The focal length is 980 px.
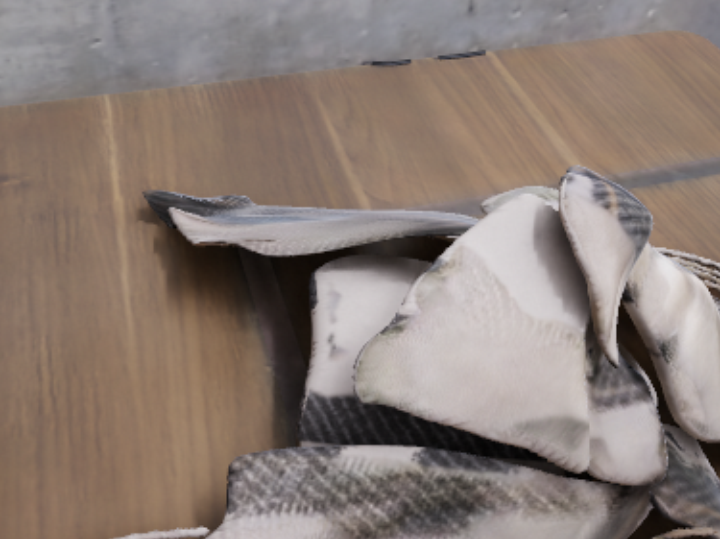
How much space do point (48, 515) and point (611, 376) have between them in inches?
11.30

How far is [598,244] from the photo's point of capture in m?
0.438

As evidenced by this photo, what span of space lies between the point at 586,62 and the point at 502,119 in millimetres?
137

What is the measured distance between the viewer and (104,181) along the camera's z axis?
722mm

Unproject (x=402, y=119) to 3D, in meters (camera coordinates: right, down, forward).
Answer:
(0.035, -0.123, 0.796)

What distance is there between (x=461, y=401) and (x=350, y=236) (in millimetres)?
141

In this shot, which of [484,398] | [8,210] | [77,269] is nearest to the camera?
[484,398]

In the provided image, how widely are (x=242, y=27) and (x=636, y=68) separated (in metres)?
0.356

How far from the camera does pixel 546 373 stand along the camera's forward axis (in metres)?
0.443

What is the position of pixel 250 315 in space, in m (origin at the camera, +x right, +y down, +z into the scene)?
(-0.068, 0.028, 0.616)

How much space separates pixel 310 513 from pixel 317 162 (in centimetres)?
35.0

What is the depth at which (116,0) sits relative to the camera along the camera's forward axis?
77.5cm

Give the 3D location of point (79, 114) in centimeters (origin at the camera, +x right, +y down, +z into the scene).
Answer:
(-22.8, -12.7, 79.3)

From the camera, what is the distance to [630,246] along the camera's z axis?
449mm

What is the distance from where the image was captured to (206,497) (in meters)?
0.512

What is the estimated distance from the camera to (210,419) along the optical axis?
1.810ft

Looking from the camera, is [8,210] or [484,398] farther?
[8,210]

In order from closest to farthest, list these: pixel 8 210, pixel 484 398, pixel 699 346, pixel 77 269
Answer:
pixel 484 398 → pixel 699 346 → pixel 77 269 → pixel 8 210

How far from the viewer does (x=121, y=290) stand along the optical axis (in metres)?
0.631

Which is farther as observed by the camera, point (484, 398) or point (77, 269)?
point (77, 269)

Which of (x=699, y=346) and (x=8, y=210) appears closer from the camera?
(x=699, y=346)

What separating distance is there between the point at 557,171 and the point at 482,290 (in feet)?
1.044

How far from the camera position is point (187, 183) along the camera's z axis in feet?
2.369
